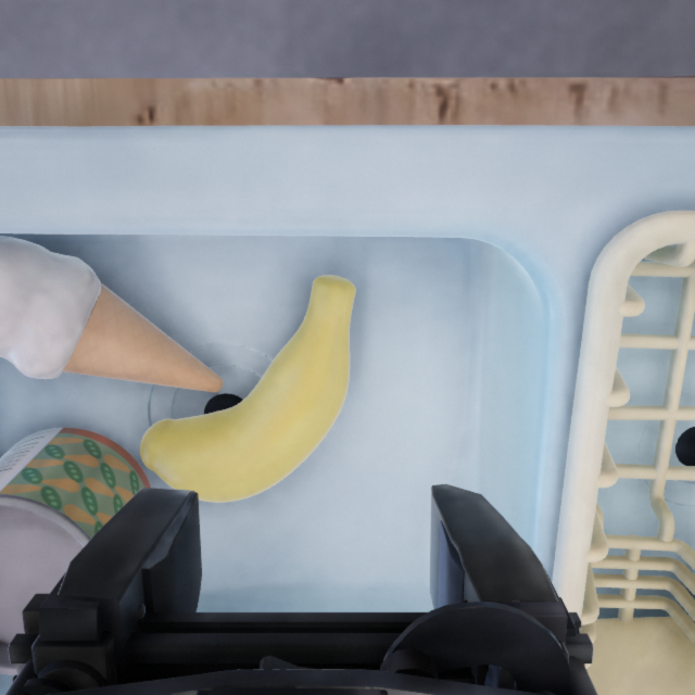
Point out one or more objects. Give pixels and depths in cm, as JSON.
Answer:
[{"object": "yellow banana", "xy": [313, 402], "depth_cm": 24.5}, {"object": "yellow dish rack", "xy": [634, 644], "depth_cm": 26.5}, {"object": "ice cream cone", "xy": [73, 333], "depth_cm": 22.7}]

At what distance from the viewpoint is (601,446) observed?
0.686 feet

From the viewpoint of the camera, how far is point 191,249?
25.8 cm

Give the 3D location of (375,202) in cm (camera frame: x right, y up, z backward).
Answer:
(0.7, 3.9, -19.7)

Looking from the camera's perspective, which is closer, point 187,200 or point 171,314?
point 187,200

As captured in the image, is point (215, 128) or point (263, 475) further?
point (263, 475)

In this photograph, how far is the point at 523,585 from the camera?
0.411ft

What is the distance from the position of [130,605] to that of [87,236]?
16.4cm

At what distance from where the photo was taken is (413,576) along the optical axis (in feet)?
0.971

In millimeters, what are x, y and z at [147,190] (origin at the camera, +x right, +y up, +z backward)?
(-54, 42, -198)

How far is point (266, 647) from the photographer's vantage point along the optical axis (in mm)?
125

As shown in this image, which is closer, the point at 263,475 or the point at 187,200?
the point at 187,200

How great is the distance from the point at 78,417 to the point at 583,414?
18.3 cm

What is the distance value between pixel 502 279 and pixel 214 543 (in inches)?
6.03

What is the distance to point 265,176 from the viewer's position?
19.6cm

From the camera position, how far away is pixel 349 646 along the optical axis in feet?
0.410

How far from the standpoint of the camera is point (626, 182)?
0.638 feet
